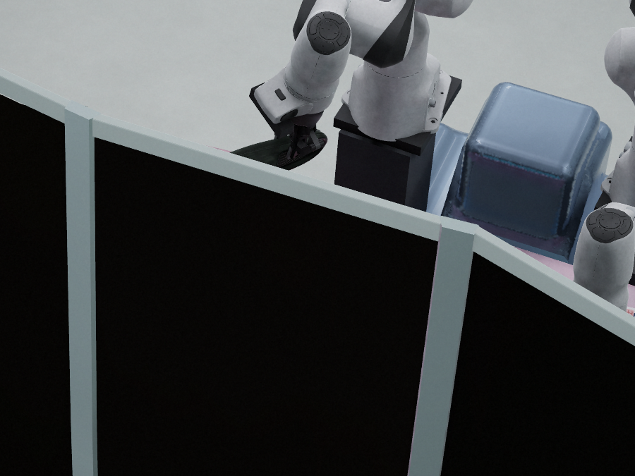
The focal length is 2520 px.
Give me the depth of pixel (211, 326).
It's roughly 3.3 m from the lens.

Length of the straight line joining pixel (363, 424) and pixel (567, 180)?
approx 1.3 m

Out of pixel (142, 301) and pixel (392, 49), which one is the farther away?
I'd go with pixel (392, 49).

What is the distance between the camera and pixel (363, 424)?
That's 3.3 m.

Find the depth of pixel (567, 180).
Pixel (567, 180) sits about 4.5 m away.

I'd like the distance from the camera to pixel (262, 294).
About 3.2 m.

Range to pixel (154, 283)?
It's roughly 3.3 m from the lens.

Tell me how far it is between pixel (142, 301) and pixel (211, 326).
~0.1 m

